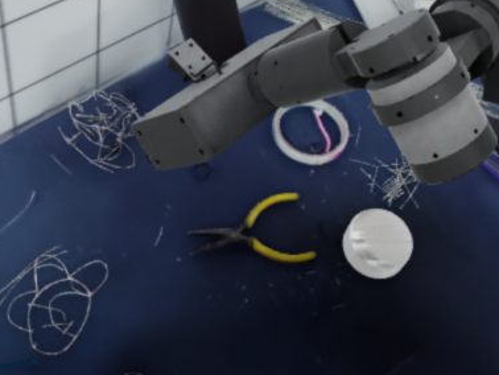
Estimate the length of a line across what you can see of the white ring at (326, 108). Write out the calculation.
True span ≈ 9.1 cm
Opposite edges: (274, 141), (348, 126)
Apparent span = √((348 − 274)² + (141 − 126)²) = 76 px
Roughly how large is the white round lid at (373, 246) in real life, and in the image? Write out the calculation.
True span ≈ 7.3 cm
Opposite edges: (353, 267), (401, 219)
Apparent span = √((401 − 353)² + (267 − 219)²) = 68 px
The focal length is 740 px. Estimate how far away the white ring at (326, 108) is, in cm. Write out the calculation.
Distance = focal length × true span ÷ apparent span = 740 × 9.1 ÷ 76 = 88.6 cm
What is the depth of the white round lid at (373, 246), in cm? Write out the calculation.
Distance = focal length × true span ÷ apparent span = 740 × 7.3 ÷ 68 = 79.4 cm
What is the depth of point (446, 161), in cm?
46.4
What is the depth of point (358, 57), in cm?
46.0
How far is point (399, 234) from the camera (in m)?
0.782
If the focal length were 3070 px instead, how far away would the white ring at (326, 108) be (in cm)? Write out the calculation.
Distance = focal length × true span ÷ apparent span = 3070 × 9.1 ÷ 76 = 367.6 cm
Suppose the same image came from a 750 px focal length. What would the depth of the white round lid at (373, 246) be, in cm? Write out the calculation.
Distance = focal length × true span ÷ apparent span = 750 × 7.3 ÷ 68 = 80.5 cm
